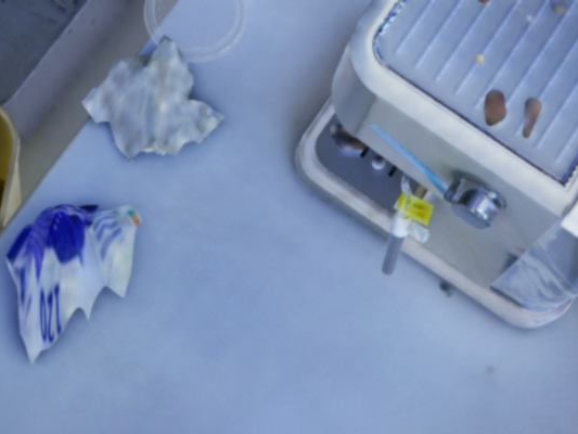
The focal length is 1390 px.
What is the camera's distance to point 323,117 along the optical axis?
113.9cm

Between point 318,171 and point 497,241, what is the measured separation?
0.609 ft

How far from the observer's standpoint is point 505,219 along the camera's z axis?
3.129ft

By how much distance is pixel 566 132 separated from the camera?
2.950 feet

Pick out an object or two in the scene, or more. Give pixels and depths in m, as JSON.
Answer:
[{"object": "large crumpled sheet", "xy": [152, 111], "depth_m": 1.146}]

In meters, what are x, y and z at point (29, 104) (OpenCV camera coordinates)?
(-0.341, -0.148, 1.829)

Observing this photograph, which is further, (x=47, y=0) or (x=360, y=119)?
(x=47, y=0)

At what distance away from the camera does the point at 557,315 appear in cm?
112.7

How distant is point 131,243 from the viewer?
1.105 m

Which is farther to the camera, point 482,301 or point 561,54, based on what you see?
point 482,301

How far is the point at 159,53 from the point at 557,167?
1.290ft

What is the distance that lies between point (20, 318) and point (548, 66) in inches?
18.18

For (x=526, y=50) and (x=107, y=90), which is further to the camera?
(x=107, y=90)

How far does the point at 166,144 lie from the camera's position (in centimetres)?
113.5

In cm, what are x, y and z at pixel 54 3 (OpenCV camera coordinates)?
(-30.0, -27.3, 177.6)

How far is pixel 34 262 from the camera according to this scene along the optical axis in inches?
42.80

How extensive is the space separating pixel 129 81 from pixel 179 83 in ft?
0.138

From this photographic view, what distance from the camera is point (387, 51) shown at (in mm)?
899
